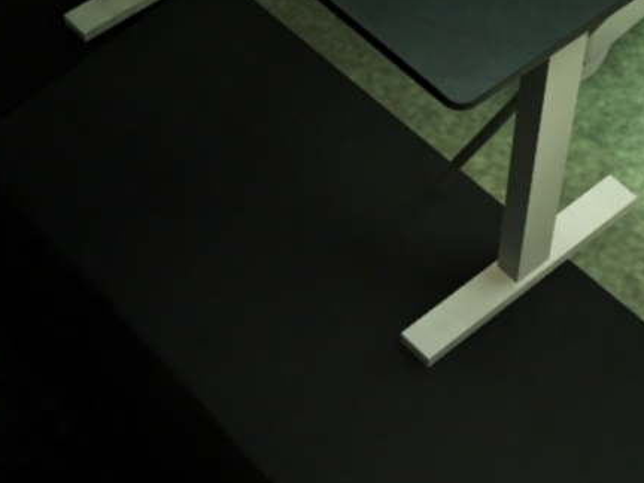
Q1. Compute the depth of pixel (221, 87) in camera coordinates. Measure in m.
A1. 2.82 m.

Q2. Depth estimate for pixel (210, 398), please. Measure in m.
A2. 2.42 m.

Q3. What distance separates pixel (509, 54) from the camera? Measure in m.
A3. 1.85 m.

